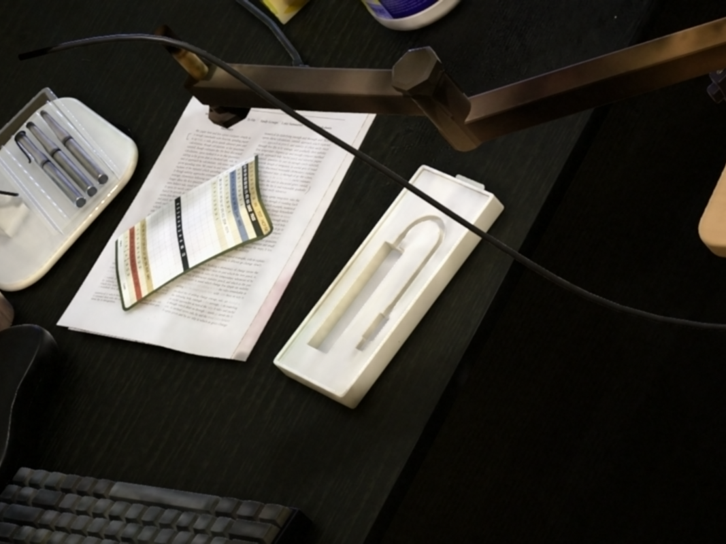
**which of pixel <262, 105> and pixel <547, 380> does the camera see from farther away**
Pixel <547, 380>

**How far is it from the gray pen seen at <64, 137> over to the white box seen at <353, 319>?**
Approx. 1.5 feet

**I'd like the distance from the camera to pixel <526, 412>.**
Approx. 11.7 feet

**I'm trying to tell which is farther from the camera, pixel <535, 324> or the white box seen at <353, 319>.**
Pixel <535, 324>

